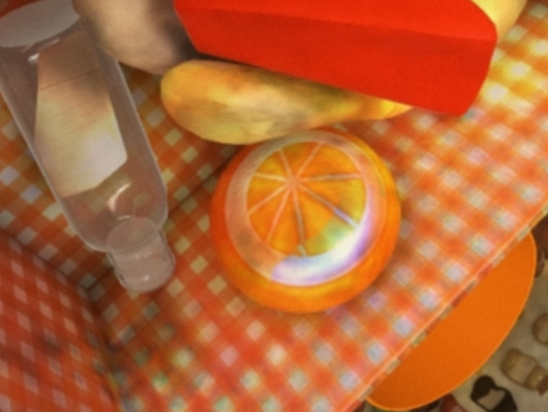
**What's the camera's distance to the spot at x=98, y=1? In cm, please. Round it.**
19 cm, roughly.

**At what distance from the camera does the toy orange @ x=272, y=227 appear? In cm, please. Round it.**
Maybe 20 cm.

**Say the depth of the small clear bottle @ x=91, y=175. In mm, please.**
The depth is 207 mm.

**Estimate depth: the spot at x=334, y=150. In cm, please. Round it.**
Somewhere near 21 cm.

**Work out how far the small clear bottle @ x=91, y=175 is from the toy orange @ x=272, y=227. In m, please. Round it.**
Around 0.05 m, point to point.

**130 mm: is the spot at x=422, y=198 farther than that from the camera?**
Yes

